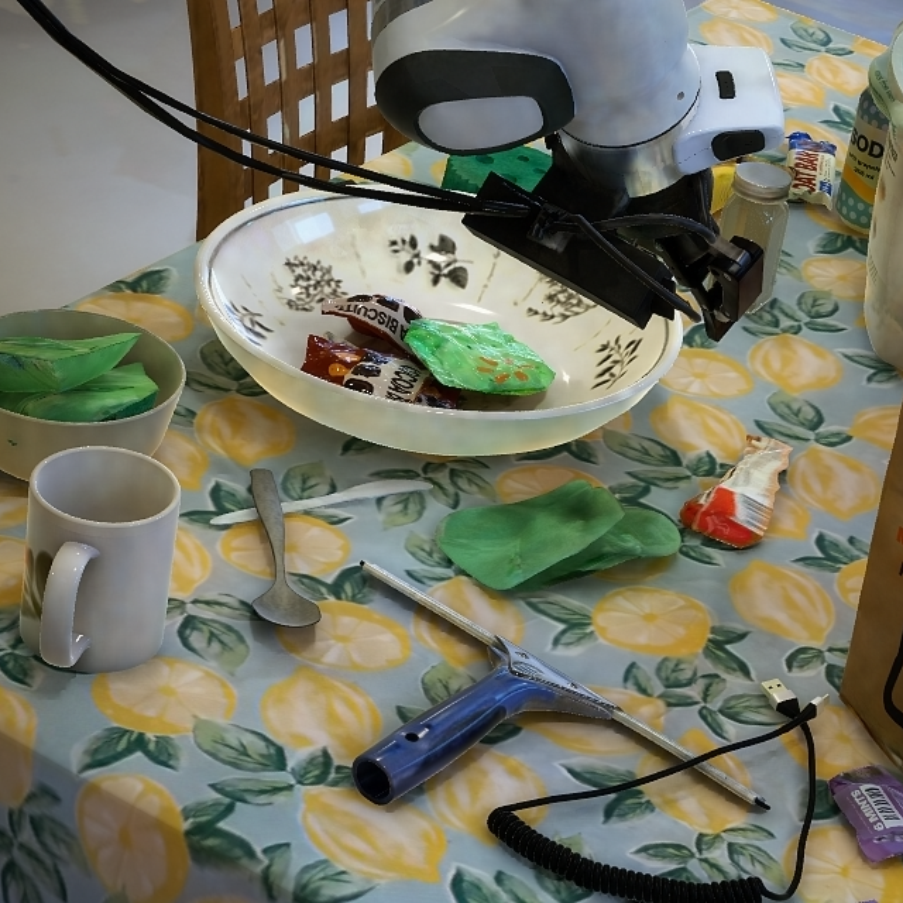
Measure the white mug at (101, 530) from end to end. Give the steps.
True size ~ 12.8 cm
Edges: (92, 672), (107, 447)
Size in pixels = sqrt((107 - 92)**2 + (672 - 447)**2) = 225 px
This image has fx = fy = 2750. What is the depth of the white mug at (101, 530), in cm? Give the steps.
Depth = focal length * true size / size in pixels = 2750 * 12.8 / 225 = 156.4 cm
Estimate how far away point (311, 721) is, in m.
1.530
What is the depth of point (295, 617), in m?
1.604
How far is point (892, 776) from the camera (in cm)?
156.3
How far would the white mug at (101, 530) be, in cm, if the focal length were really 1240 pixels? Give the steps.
Depth = focal length * true size / size in pixels = 1240 * 12.8 / 225 = 70.5 cm
